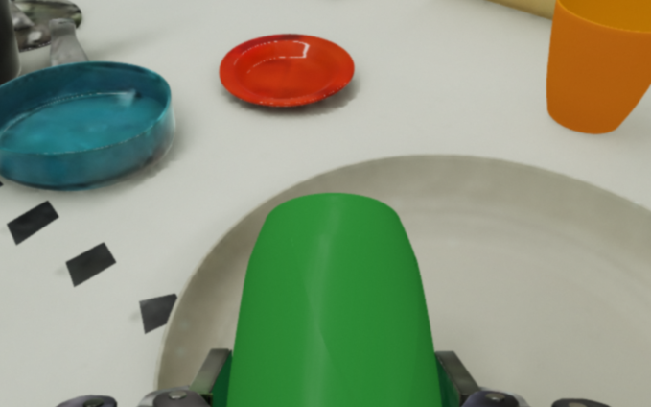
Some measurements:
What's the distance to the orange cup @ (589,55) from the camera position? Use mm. 357 millimetres
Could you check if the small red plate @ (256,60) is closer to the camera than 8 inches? No
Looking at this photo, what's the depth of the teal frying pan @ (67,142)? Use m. 0.370 metres
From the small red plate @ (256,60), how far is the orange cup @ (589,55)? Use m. 0.236 metres
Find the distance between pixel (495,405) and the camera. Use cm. 14.0 centimetres
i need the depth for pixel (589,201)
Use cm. 29.8 centimetres
